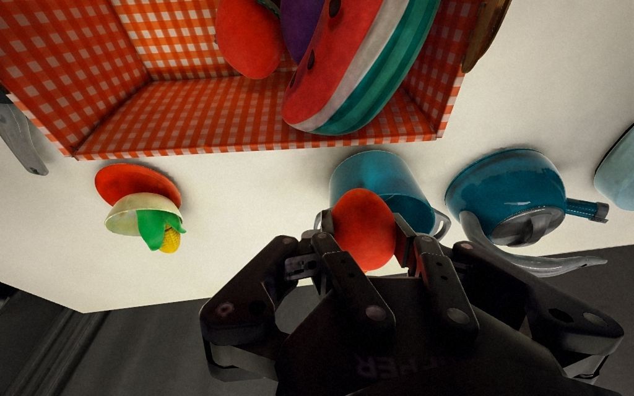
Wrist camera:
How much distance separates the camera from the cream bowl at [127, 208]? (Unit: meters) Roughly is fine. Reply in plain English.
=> In camera coordinates, the cream bowl at [127, 208] has a depth of 0.27 meters.
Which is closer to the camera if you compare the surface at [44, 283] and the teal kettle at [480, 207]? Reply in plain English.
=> Of the surface at [44, 283] and the teal kettle at [480, 207], the shallower in depth is the teal kettle at [480, 207].
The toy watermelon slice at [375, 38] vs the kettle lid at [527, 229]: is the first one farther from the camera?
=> No
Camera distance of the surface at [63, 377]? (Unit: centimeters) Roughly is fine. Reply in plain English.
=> Seen from the camera, the surface at [63, 377] lies at a depth of 119 centimeters.
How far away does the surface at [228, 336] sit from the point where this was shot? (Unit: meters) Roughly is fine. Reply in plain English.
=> The z-distance from the camera to the surface at [228, 336] is 0.07 meters.
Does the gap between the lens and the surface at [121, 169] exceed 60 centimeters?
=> No
